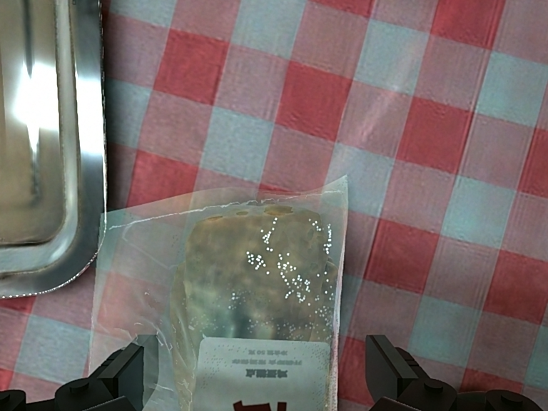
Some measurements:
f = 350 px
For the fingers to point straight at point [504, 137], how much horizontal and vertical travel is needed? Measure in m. 0.116 m to the right, 0.095 m up
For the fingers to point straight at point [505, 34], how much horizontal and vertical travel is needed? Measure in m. 0.115 m to the right, 0.143 m up
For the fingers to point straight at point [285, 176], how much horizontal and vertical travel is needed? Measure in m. 0.010 m to the right, 0.076 m up
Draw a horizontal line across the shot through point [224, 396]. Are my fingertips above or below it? above
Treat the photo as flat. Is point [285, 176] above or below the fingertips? above
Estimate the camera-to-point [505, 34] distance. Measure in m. 0.167 m
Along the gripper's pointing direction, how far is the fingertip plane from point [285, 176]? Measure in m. 0.022 m
